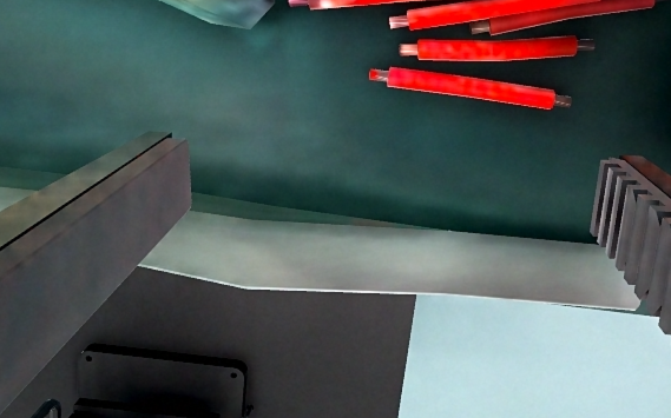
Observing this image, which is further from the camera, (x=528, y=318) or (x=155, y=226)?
(x=528, y=318)

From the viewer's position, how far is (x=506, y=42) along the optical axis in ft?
0.501

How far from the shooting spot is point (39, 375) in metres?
0.713

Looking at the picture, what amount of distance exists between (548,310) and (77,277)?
1.003m

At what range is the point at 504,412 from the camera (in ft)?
3.463

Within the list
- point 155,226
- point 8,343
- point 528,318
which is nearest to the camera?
point 8,343

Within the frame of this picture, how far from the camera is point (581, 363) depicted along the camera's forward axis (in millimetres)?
1011

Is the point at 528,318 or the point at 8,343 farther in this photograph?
the point at 528,318

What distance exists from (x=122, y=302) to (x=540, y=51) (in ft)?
1.974

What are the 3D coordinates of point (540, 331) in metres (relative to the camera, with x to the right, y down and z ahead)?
(0.337, 0.200, 1.000)

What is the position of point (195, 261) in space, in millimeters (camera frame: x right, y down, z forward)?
(-32, 12, 152)

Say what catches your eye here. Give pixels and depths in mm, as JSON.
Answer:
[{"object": "stray wire", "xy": [458, 86], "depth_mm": 157}]

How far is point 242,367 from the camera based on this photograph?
0.674m

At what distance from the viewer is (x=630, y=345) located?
3.252 feet

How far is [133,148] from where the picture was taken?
0.091 meters

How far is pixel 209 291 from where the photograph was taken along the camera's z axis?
25.97 inches

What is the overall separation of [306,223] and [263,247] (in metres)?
0.011

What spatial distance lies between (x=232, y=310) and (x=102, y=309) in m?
0.134
